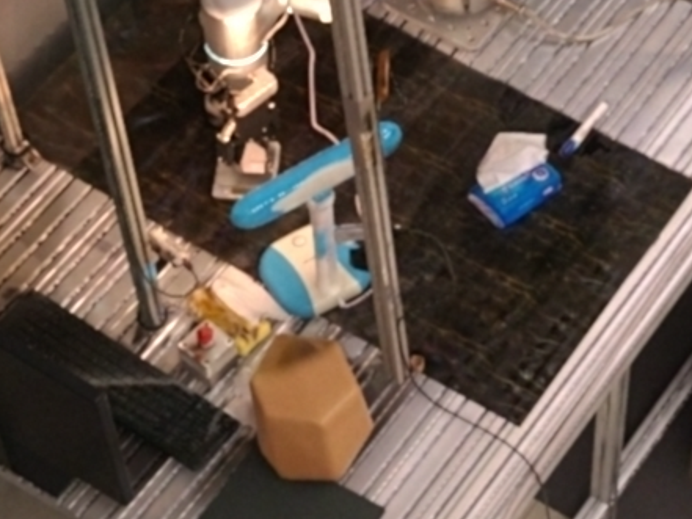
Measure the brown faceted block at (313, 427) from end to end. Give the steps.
Real size ≈ 24.3 cm
Endpoints: (292, 334), (326, 479)
Size in the image = √((326 − 292)² + (479 − 334)²) = 149 px
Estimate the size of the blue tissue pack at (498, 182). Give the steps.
Real size ≈ 16.4 cm
Endpoints: (471, 201), (545, 150)
Size in the image = √((545 − 471)² + (201 − 150)²) = 90 px
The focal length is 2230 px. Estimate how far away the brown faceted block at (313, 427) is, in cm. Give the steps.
Distance from the camera = focal length × real size ÷ size in the image = 2230 × 24.3 ÷ 149 = 363.7 cm
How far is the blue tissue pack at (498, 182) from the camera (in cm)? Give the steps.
Distance from the camera = focal length × real size ÷ size in the image = 2230 × 16.4 ÷ 90 = 406.4 cm
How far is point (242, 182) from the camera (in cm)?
399.5
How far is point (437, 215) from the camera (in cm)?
400.3
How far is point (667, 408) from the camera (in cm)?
446.3
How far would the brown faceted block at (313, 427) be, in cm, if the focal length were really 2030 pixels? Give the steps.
Distance from the camera = focal length × real size ÷ size in the image = 2030 × 24.3 ÷ 149 = 331.1 cm
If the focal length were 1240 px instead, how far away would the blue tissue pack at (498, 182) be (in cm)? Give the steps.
Distance from the camera = focal length × real size ÷ size in the image = 1240 × 16.4 ÷ 90 = 226.0 cm
